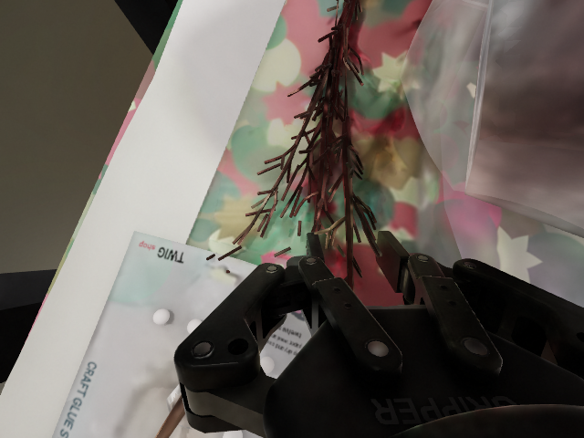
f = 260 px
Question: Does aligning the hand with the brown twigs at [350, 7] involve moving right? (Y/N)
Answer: Y

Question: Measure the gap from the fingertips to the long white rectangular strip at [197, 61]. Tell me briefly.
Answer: Around 0.181 metres, I'd say.

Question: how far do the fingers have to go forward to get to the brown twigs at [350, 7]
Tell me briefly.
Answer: Around 0.090 metres to go.

